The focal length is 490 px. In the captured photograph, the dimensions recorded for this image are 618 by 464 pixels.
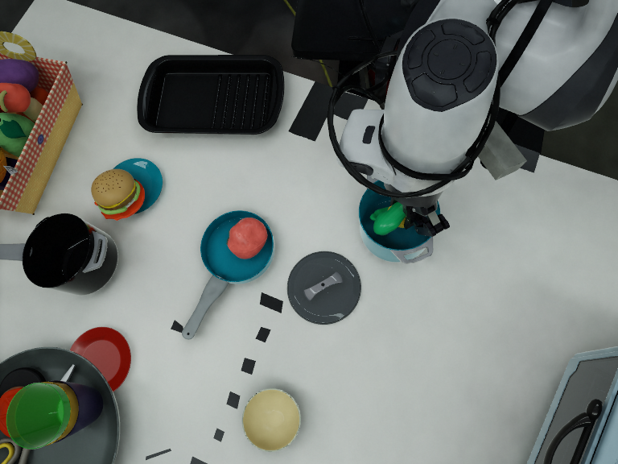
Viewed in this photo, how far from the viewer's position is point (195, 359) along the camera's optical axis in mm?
733

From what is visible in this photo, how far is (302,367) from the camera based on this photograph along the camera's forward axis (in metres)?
0.71

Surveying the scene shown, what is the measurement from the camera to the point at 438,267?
73.8 cm

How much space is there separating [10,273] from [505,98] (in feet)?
2.57

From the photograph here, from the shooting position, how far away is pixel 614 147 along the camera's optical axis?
154.1cm

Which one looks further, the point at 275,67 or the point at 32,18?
the point at 32,18

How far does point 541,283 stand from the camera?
28.17 inches

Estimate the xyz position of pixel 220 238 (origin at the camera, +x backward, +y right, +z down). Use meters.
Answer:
(-0.786, -0.142, 0.010)

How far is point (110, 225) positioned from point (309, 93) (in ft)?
1.32

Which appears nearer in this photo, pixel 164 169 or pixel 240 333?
pixel 240 333

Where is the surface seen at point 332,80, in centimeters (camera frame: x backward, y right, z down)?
(-171.9, 8.3, -52.8)

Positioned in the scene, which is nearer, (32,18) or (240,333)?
(240,333)

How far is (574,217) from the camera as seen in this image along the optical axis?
0.74 m

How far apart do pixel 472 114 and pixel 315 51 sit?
53.6 centimetres

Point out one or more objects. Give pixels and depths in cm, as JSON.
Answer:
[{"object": "pale hemisphere", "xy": [282, 416], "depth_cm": 69.4}, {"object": "black baking tray", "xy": [221, 95], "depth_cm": 86.8}, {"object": "lid", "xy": [338, 290], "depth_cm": 73.2}, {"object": "black pot", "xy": [65, 255], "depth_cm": 80.2}, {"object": "purple cup", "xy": [95, 405], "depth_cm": 68.3}]

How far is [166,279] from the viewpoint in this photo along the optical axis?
30.57 inches

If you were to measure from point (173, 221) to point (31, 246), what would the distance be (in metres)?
0.21

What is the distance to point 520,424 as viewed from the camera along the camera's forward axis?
2.173 ft
